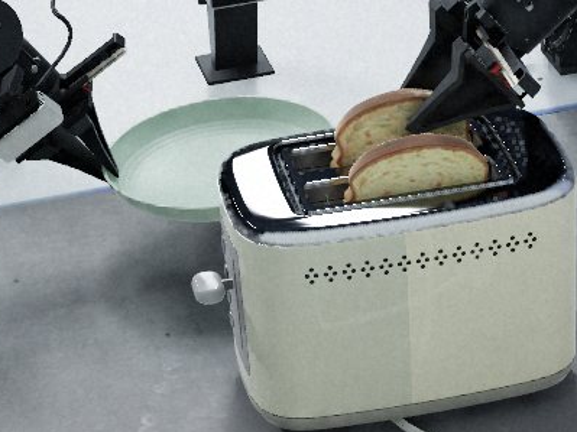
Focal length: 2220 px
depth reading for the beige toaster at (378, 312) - 5 feet
